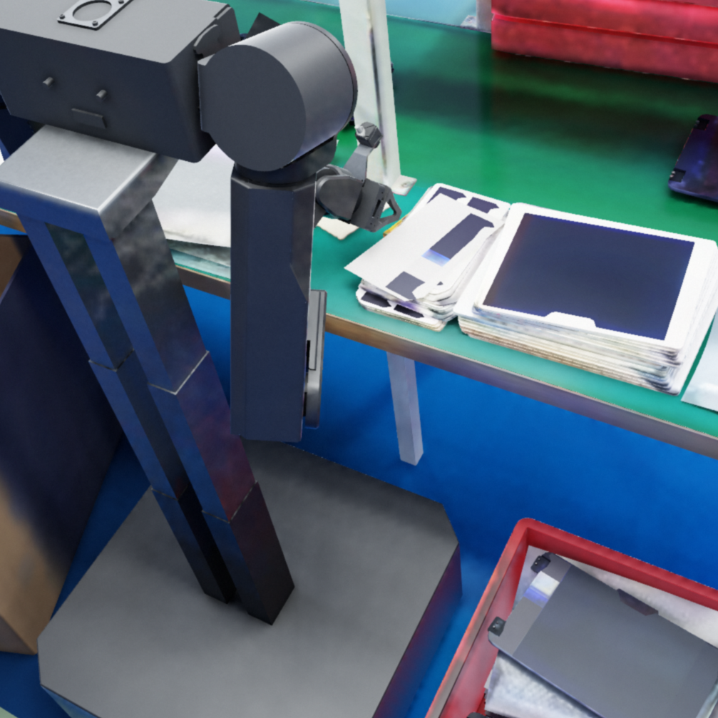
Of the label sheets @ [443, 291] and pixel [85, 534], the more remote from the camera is pixel [85, 534].
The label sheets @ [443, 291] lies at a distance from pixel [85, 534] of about 1.18 meters.
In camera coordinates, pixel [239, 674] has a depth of 1.60 meters.
